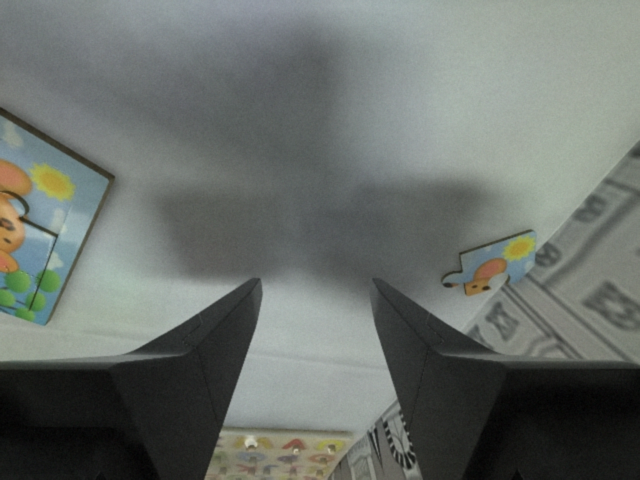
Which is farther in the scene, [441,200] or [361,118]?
[441,200]

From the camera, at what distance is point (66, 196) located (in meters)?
0.120

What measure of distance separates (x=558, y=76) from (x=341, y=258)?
0.411 feet

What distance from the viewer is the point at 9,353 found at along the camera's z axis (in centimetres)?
19.7

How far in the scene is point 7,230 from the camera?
127 millimetres

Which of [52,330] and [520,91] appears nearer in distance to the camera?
[520,91]

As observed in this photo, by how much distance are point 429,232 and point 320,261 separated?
0.066 m

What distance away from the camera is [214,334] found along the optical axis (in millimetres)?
72

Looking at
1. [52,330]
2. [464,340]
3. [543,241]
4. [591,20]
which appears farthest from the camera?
[52,330]

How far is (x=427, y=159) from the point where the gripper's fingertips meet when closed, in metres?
0.082

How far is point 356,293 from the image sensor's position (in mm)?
168

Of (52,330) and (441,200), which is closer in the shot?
(441,200)

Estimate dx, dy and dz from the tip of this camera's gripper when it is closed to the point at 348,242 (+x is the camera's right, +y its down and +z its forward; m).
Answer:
(0.019, -0.021, 0.027)

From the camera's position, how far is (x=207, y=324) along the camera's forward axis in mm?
74

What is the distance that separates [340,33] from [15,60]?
12.3 cm

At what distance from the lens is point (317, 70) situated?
9.6cm

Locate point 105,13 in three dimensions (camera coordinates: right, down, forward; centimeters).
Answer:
(-7.5, -7.9, 8.5)

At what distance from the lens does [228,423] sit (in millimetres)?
287

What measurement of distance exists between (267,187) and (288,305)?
0.089 meters

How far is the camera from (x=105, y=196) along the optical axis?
121 millimetres

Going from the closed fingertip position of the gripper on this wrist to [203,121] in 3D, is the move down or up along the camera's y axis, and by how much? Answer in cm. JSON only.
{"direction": "up", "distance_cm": 7.4}

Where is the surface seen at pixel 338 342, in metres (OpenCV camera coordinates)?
(0.015, 0.085, 0.200)

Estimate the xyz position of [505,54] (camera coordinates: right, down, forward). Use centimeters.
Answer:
(7.2, -7.2, 9.4)

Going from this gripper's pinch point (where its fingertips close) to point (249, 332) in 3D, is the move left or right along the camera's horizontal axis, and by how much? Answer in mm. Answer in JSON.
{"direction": "left", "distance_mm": 27}

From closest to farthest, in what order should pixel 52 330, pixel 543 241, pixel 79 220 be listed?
pixel 79 220 → pixel 543 241 → pixel 52 330

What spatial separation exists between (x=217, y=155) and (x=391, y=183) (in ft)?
0.280
